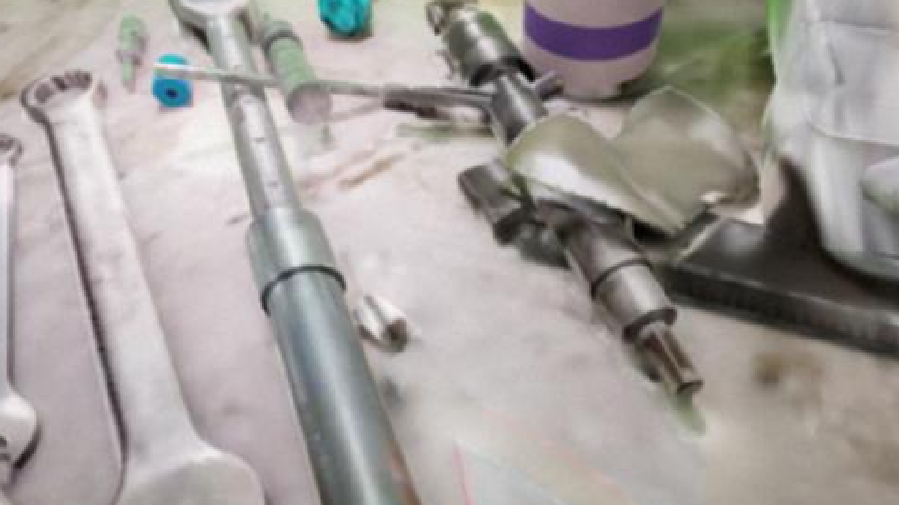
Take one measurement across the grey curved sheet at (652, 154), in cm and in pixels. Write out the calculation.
Real size ≈ 8.4 cm
Opposite edges: (551, 114), (749, 193)
Apparent size = sqrt((749 - 551)^2 + (193 - 114)^2) = 213 px
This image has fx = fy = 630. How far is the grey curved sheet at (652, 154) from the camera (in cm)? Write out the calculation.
Depth = focal length * real size / apparent size = 630 * 8.4 / 213 = 24.8 cm
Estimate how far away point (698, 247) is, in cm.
22.7
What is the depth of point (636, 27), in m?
0.277
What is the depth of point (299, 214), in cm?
22.6
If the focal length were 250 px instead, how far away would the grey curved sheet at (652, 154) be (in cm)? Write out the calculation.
Depth = focal length * real size / apparent size = 250 * 8.4 / 213 = 9.9 cm
